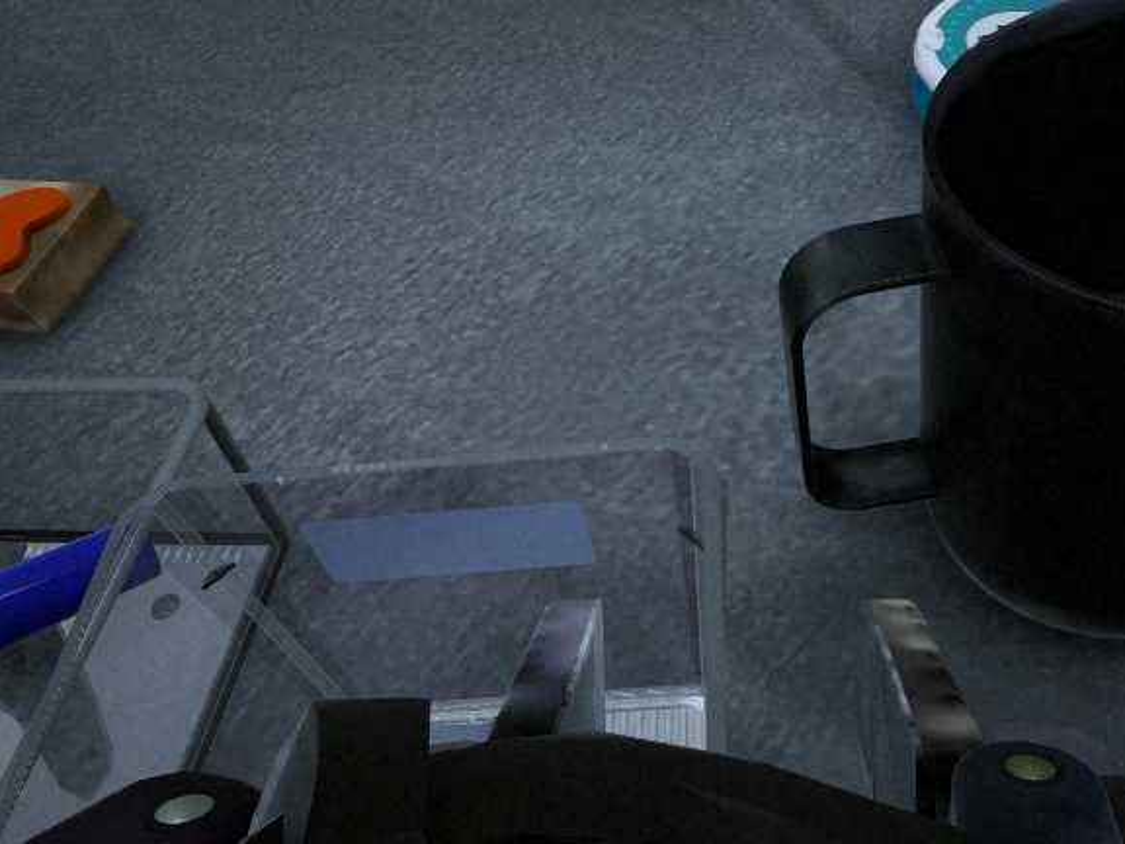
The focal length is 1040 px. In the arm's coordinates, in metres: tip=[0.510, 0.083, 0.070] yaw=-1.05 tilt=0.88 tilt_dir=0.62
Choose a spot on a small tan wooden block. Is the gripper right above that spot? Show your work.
Small tan wooden block: at (28, 254)
Spot straight below the gripper: below the picture
Gap right in the picture ≈ -0.222 m
Gap up in the picture ≈ 0.182 m
Picture right, in the arm's axes = (cos(yaw), sin(yaw)) = (cos(-1.05), sin(-1.05)) = (0.498, -0.867)
Picture up, in the arm's axes = (-sin(yaw), cos(yaw)) = (0.867, 0.498)
Move = gap right × picture right + gap up × picture up = -0.222 × (0.498, -0.867) + 0.182 × (0.867, 0.498) = (0.047, 0.283) m
Target = tip + move = (0.510, 0.083) + (0.047, 0.283) = (0.557, 0.366) m
Length of the move = √(0.047² + 0.283²) = 0.287 m
Lined up (within 0.02 m)? 0.287 ≥ 0.02, so no
